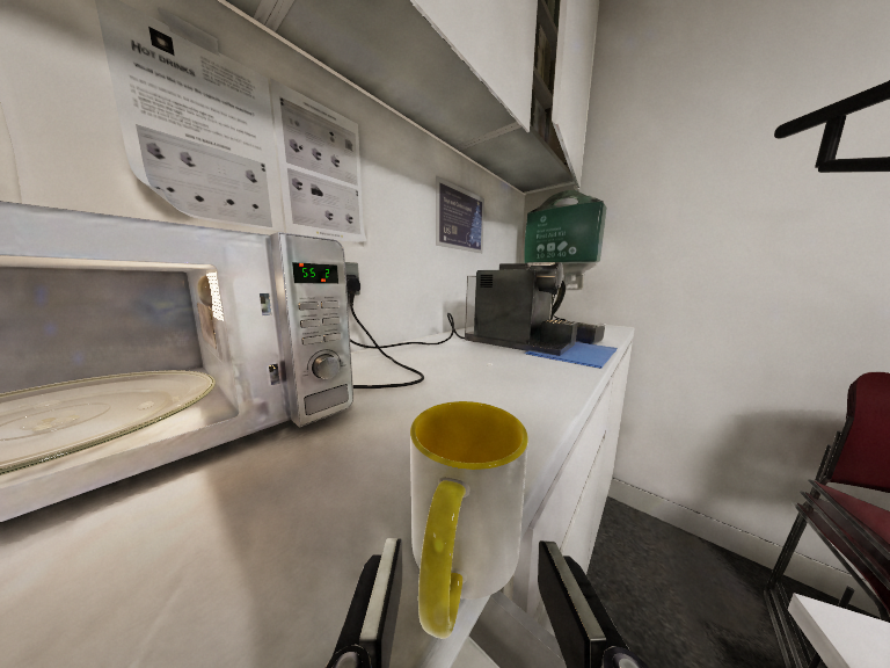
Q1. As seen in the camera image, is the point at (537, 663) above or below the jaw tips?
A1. below

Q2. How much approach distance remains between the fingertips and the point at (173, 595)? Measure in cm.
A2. about 4.7 cm

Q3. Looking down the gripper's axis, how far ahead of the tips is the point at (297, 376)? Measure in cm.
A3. about 21.1 cm

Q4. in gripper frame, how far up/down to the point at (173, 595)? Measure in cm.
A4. 7.1 cm down

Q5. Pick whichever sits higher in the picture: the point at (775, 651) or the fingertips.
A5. the fingertips

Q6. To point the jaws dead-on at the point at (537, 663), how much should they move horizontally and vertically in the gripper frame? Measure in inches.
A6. 3.0 in to the right, then 8.5 in down

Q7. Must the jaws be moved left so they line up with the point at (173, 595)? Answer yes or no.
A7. yes

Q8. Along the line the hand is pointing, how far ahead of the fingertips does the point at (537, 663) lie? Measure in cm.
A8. about 12.1 cm

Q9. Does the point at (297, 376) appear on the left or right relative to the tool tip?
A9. left

